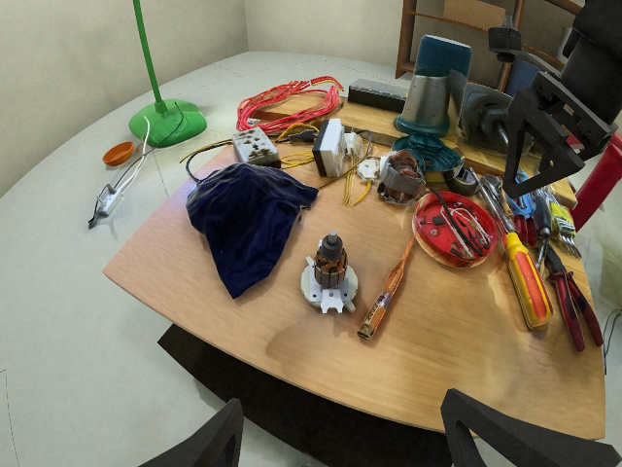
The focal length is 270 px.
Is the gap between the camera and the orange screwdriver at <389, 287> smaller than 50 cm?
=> Yes
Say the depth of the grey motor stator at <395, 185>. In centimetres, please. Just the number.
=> 33.1
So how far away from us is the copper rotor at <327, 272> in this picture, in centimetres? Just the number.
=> 22.5
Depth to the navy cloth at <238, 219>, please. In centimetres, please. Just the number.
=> 27.1
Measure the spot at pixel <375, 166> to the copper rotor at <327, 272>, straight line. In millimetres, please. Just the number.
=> 224
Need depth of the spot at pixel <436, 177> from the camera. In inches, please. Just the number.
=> 13.6
